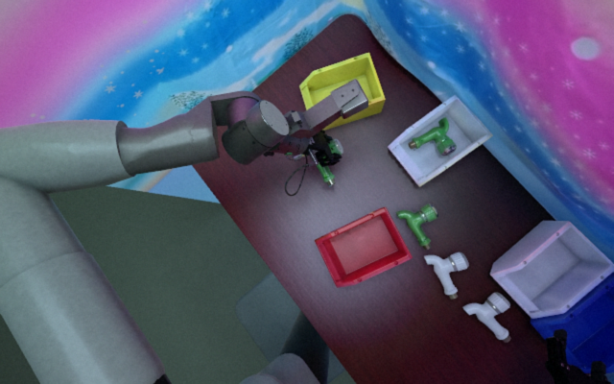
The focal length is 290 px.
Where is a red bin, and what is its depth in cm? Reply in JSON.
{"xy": [371, 231], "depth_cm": 71.4}
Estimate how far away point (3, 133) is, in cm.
33.4
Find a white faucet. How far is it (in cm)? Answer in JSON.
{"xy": [496, 298], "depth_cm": 63.7}
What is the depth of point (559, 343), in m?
0.51
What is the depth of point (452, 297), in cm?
65.9
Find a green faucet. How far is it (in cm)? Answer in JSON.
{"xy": [443, 144], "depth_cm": 67.8}
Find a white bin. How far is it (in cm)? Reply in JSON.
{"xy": [548, 268], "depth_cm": 65.9}
